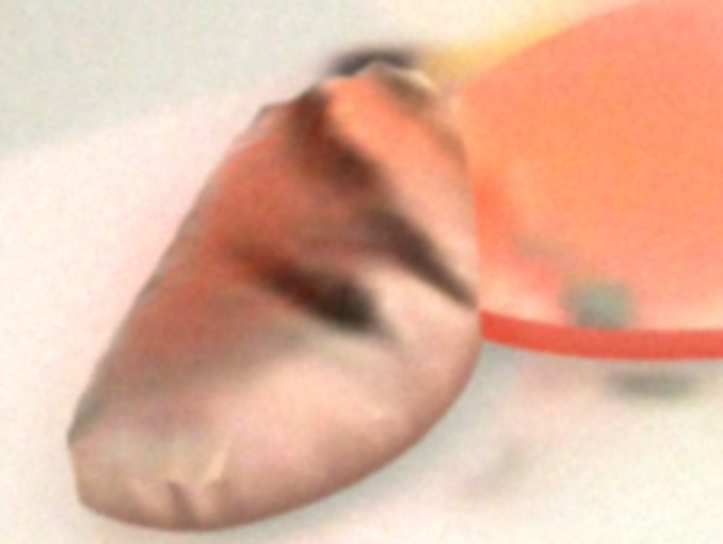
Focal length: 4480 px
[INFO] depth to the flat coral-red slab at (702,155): 25.3 in.
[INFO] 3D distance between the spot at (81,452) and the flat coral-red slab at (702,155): 4.2 in.
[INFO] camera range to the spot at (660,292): 24.3 in.
